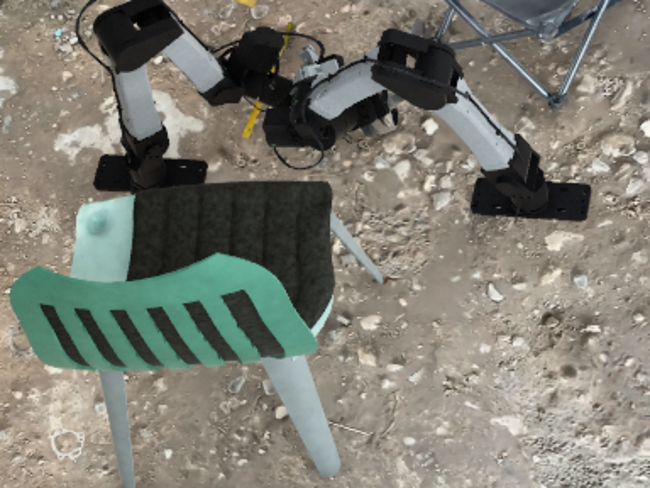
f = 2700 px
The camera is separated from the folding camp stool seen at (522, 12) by 15 feet.
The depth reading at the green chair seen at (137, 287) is 13 feet.
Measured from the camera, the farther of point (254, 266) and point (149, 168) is point (149, 168).
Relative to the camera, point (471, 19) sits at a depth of 15 feet.
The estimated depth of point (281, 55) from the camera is 16 feet.
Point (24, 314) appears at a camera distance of 13 feet.
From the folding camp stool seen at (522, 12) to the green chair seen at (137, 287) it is 3 feet.
